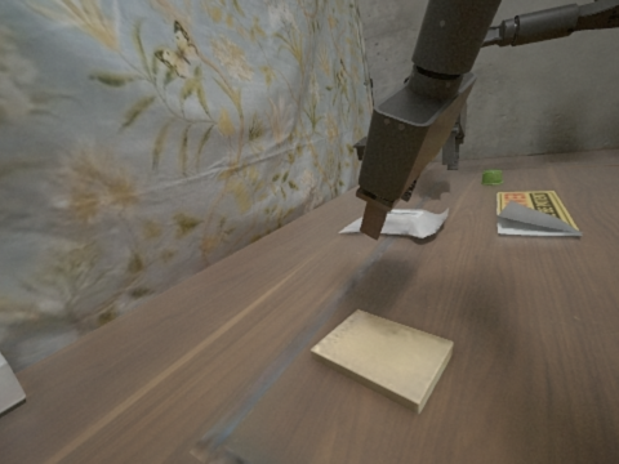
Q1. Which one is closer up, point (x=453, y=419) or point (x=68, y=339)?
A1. Point (x=453, y=419), by the look of it.

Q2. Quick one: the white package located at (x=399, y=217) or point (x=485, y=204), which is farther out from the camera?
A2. That would be point (x=485, y=204).

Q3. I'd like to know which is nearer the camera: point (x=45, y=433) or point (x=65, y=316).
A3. The closer one is point (x=45, y=433).

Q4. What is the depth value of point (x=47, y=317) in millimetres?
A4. It's roughly 335 mm from the lens.

